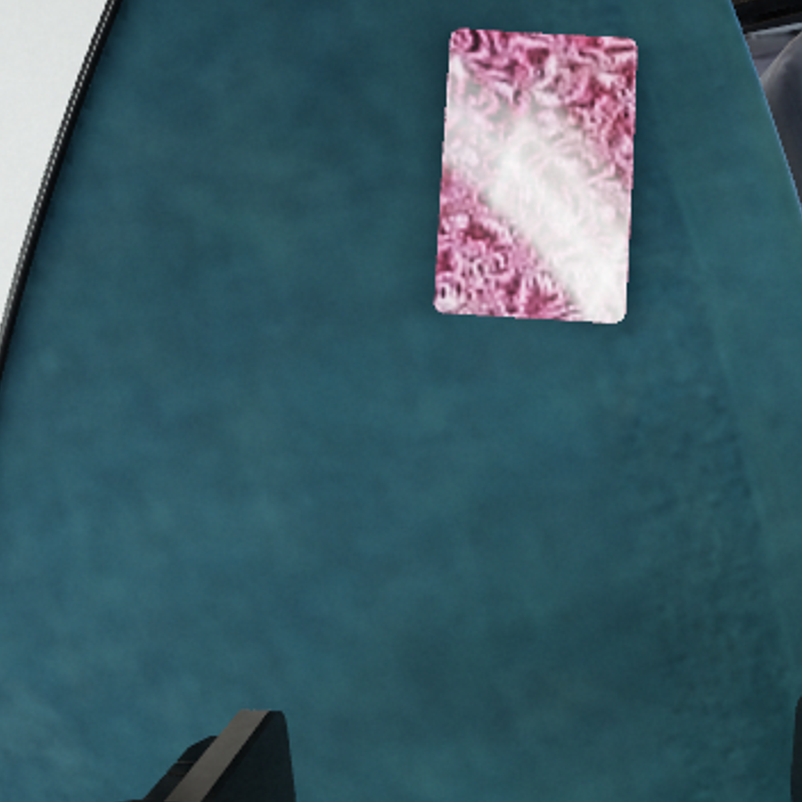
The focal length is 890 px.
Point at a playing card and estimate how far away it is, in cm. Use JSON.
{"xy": [557, 94], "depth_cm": 25.0}
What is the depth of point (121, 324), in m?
0.266
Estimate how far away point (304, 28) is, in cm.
25.3
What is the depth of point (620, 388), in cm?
25.9
